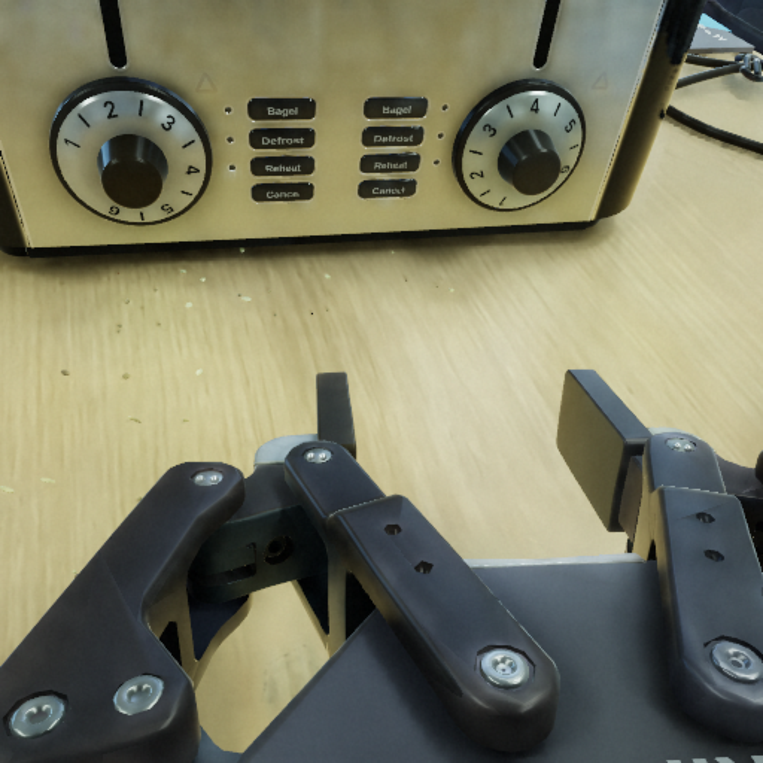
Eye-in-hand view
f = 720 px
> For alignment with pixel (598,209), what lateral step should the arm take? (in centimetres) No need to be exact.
9 cm to the right.
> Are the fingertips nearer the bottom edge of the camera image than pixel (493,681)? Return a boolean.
False.
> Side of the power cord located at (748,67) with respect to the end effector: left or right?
Right, I think.
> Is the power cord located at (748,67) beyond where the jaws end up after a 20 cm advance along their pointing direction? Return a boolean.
true
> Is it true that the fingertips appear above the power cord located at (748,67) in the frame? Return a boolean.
False.
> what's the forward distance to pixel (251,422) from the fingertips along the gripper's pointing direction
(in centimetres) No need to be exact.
5 cm.
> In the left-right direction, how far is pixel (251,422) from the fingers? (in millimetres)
From here, 55 mm to the left.
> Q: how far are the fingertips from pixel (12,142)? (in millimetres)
Estimated at 170 mm.
